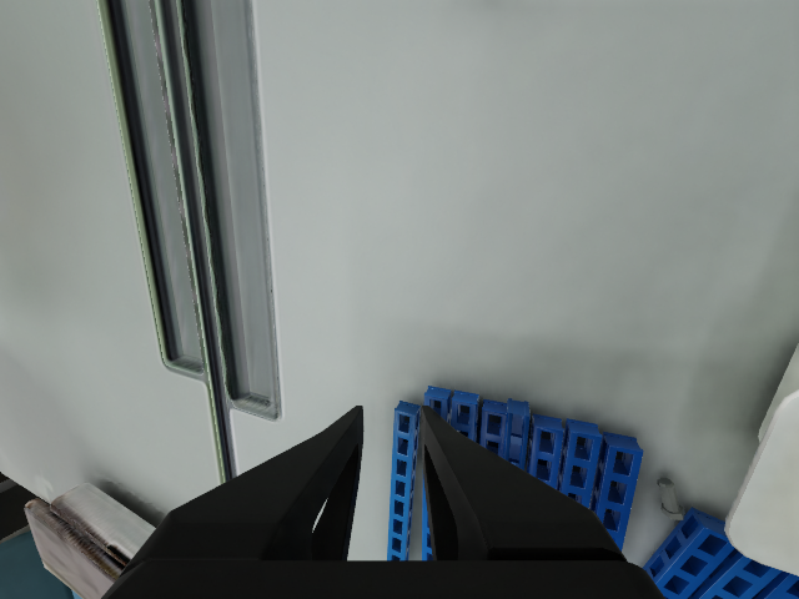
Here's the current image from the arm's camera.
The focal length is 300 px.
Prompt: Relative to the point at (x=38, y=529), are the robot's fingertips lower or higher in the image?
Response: Higher.

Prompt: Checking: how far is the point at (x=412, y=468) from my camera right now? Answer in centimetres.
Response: About 13.3 centimetres.

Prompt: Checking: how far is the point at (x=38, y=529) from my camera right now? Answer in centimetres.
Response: About 24.1 centimetres.

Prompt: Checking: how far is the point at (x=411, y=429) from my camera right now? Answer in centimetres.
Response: About 12.7 centimetres.

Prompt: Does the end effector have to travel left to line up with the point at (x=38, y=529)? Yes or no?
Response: Yes.

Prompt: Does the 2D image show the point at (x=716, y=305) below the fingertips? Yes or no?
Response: No.

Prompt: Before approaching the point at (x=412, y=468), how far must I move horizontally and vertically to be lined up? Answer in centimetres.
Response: Right by 0.9 centimetres; down by 3.0 centimetres.

